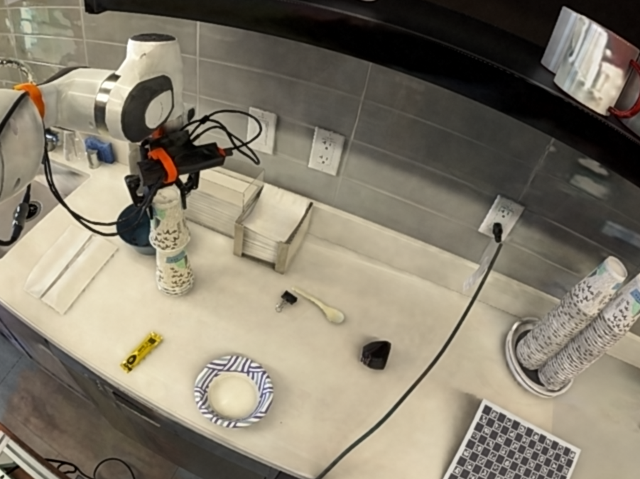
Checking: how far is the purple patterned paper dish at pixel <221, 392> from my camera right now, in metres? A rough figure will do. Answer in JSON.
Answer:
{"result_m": 0.72}
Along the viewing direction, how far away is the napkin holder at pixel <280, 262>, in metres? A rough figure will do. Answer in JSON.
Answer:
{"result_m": 0.93}
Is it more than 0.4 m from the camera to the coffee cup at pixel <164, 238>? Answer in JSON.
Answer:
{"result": true}
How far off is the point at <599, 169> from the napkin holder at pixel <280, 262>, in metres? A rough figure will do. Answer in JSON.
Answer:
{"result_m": 0.76}
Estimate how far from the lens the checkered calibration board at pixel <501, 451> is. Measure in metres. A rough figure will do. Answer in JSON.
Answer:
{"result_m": 0.69}
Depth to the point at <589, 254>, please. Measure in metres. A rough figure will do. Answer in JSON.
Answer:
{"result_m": 0.82}
